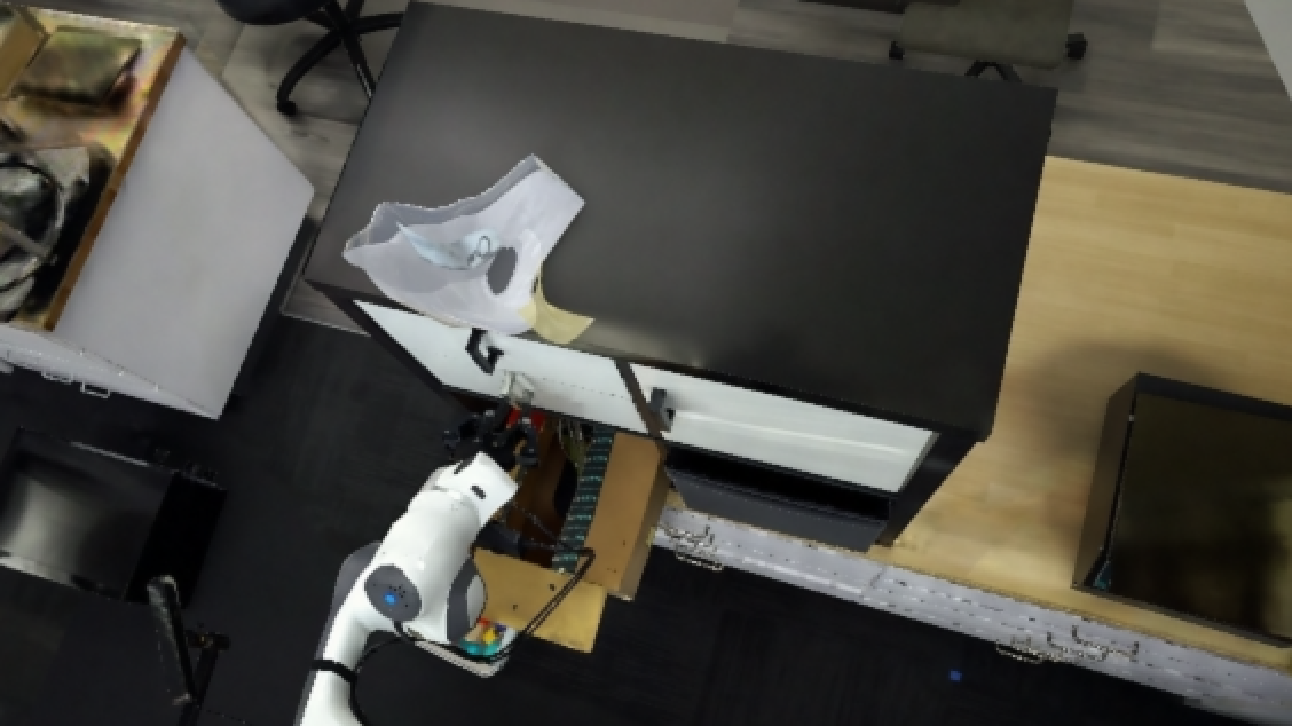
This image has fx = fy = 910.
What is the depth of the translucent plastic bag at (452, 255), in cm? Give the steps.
Physical span ≈ 21.3 cm
Edges: (353, 263), (551, 248)
Span in pixels = sqrt((551 - 353)^2 + (263 - 248)^2) = 199 px
Distance = focal length * physical span / span in pixels = 910 * 21.3 / 199 = 97.4 cm
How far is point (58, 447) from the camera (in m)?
2.595
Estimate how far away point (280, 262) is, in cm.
286.3
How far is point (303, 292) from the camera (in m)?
2.962
